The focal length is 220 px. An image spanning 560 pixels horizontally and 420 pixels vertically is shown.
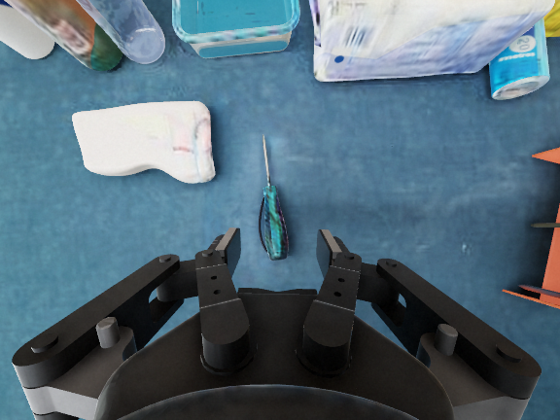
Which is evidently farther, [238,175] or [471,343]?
[238,175]

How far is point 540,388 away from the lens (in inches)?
10.30

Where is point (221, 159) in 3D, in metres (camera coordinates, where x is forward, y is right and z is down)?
(0.286, -0.077, -0.065)

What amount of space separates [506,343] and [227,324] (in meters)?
0.076

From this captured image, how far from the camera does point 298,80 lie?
29.1cm

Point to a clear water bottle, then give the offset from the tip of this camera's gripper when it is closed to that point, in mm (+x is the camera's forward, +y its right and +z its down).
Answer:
(135, 31), offset (96, -164, -226)

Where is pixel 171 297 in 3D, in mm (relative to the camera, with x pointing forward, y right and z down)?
(104, -52, 41)

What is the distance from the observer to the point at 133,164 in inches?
10.07

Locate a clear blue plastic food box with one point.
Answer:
[265, 42]

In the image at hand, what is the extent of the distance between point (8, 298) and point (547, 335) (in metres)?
0.669

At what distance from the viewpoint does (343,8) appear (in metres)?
0.203

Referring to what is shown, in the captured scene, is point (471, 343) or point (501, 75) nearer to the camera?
point (471, 343)

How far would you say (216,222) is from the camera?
0.920 feet

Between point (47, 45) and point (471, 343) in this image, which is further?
point (47, 45)

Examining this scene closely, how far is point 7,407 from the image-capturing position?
0.270 metres

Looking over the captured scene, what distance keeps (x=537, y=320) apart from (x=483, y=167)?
0.194m

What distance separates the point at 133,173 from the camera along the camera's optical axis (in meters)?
0.278

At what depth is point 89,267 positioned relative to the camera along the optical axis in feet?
0.916

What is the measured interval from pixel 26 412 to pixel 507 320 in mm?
598
